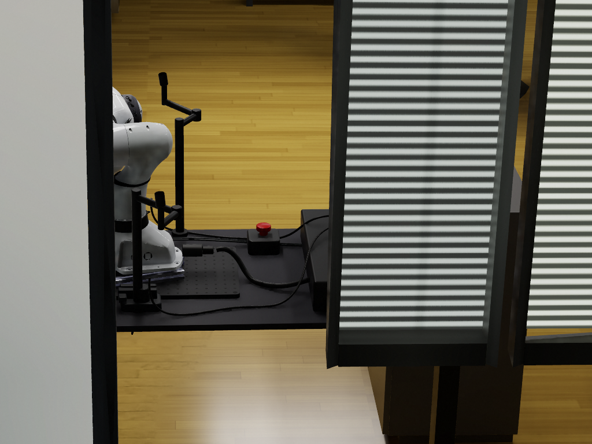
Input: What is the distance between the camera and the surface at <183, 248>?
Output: 15.1 ft
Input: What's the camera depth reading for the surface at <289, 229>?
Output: 16.2 ft
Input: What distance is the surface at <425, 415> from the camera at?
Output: 18.3 ft
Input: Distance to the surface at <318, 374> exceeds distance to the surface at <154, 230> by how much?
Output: 4.9 ft
